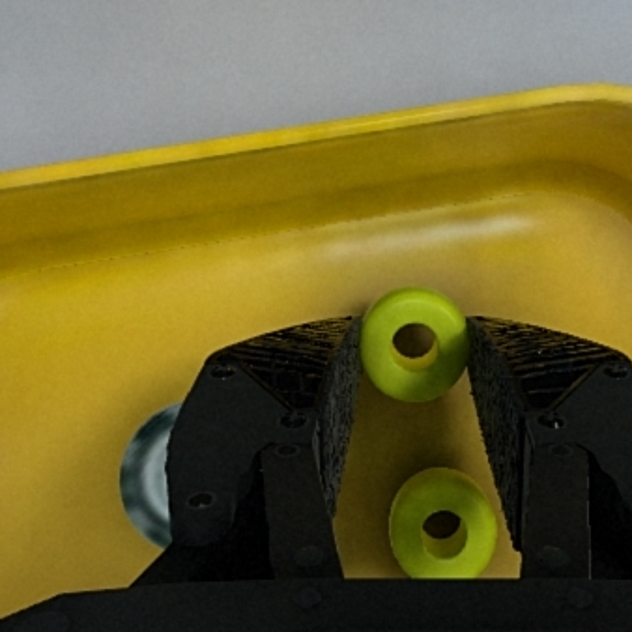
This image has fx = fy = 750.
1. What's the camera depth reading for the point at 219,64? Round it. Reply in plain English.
The depth of the point at 219,64 is 23cm.
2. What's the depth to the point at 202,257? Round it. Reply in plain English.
From where the picture was taken, the point at 202,257 is about 23cm away.
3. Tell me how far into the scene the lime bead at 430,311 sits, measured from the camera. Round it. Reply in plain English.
Measured from the camera, the lime bead at 430,311 is 18cm away.
